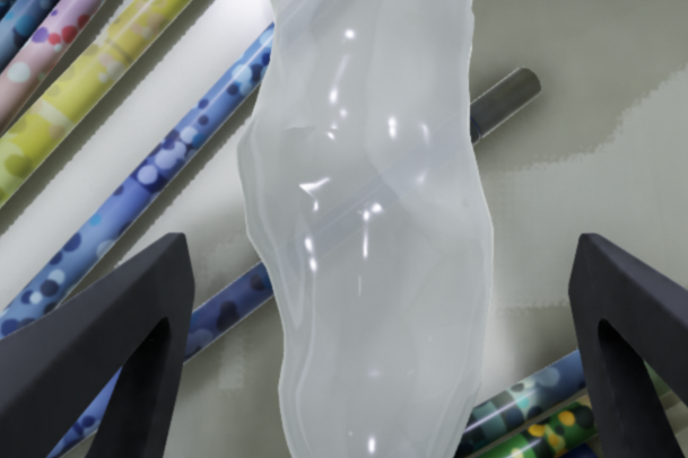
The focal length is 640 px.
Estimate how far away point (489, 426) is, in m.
0.136
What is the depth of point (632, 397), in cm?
9.7
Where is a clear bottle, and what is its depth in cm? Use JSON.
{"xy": [339, 183], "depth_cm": 11.3}
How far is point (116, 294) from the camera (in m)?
0.085
